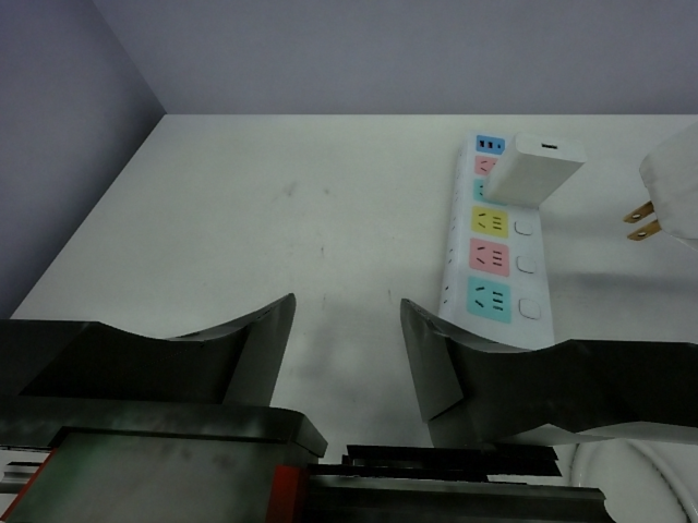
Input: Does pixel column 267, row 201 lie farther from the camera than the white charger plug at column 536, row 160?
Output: Yes.
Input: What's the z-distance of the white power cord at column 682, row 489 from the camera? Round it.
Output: Roughly 14 cm from the viewpoint.
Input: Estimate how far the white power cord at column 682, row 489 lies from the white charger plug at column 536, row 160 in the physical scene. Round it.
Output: Roughly 24 cm.
